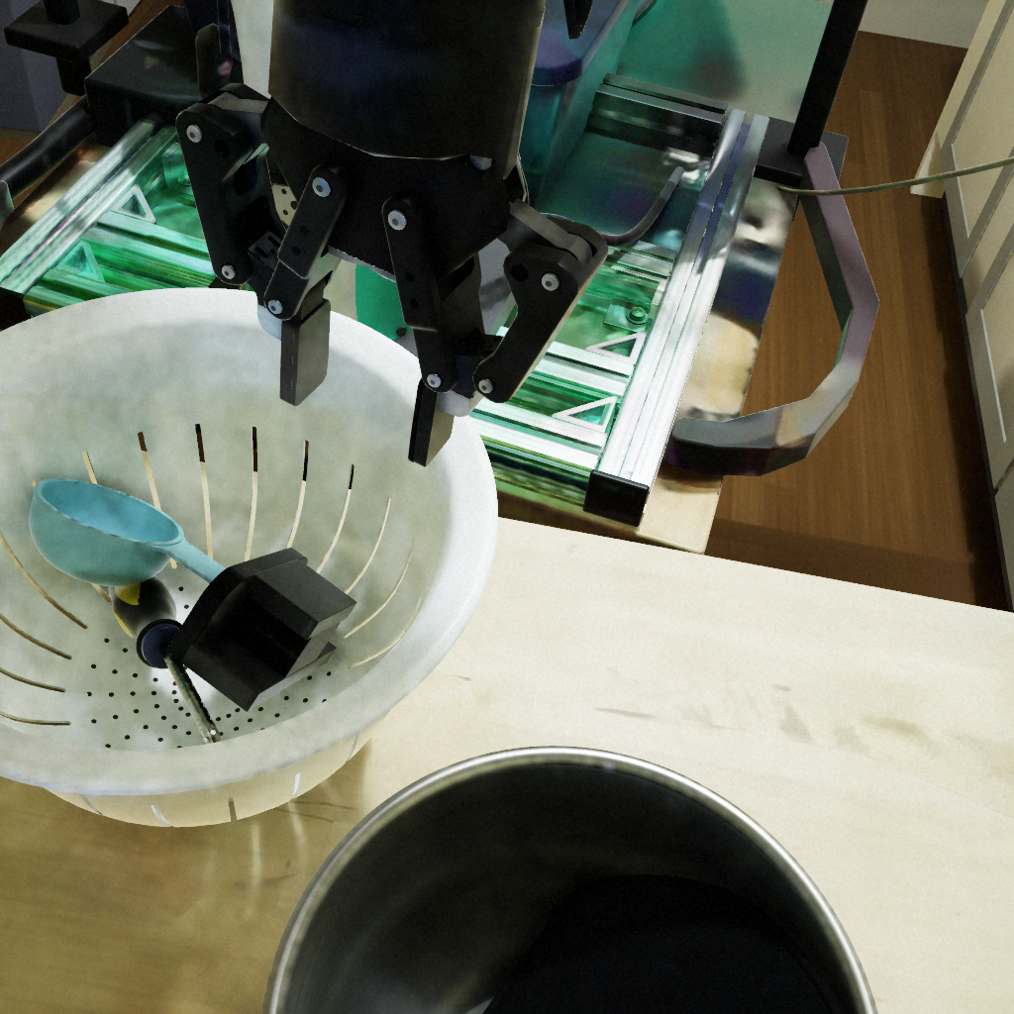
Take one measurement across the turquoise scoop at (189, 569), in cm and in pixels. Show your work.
Actual size ≈ 15.8 cm
Edge pixels: (69, 479), (319, 667)
Size in the image = √((319 - 69)² + (667 - 479)²) = 313 px
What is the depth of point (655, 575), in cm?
67.5
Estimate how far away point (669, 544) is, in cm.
78.4
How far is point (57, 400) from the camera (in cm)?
54.6
